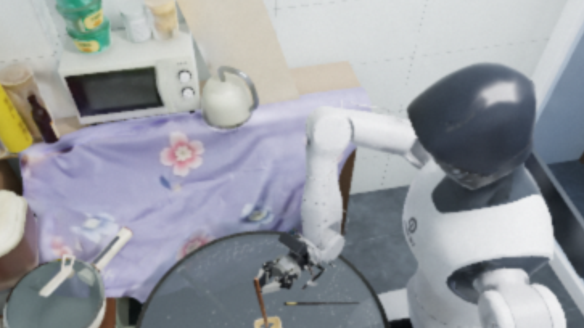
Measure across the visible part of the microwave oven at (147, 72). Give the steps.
Physical size ≈ 46.3 cm
Edge pixels: (62, 83), (196, 67)
Size in pixels = √((196 - 62)² + (83 - 67)²) = 135 px
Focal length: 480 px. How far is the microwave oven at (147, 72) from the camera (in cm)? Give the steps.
Distance from the camera = focal length · physical size / size in pixels = 480 · 46.3 / 135 = 164.6 cm
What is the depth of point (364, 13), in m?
1.898
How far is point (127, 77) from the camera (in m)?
1.669
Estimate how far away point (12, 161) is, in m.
2.021
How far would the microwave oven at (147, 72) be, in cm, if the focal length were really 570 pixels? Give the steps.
Distance from the camera = focal length · physical size / size in pixels = 570 · 46.3 / 135 = 195.5 cm
